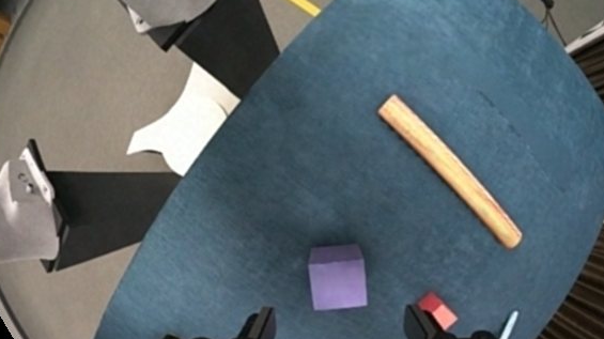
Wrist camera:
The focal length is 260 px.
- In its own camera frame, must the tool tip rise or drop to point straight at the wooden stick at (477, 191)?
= up
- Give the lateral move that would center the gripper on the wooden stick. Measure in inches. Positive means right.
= +6.0
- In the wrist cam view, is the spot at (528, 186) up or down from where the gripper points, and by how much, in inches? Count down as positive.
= -2.5
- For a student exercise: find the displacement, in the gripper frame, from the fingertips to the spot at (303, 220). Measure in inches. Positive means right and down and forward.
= (-1.4, -1.6, +4.9)
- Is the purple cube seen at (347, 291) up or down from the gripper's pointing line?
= down
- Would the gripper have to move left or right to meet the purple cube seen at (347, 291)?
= right
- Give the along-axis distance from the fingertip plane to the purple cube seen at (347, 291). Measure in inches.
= 2.9
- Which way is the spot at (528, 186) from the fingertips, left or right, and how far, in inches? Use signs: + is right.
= +10.1
